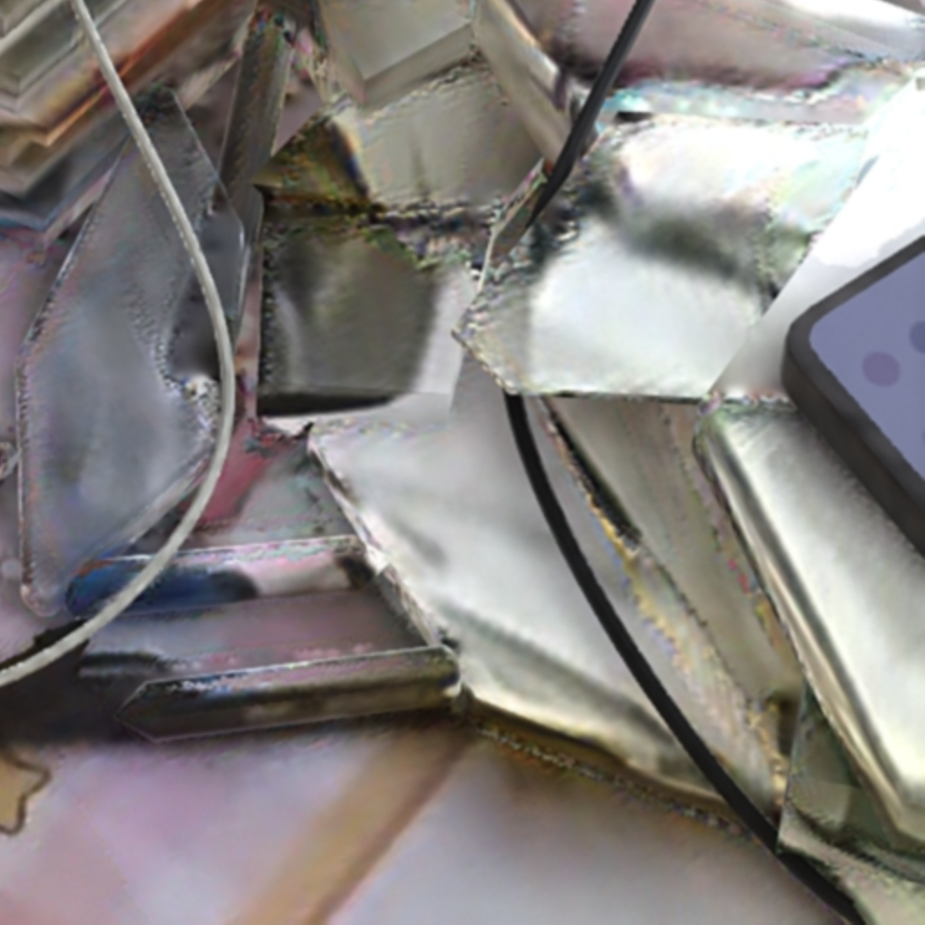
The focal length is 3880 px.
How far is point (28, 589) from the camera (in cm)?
77.9
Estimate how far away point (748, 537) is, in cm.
76.5
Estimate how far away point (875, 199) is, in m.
0.829
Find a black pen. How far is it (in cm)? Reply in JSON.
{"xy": [403, 674], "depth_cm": 77.2}
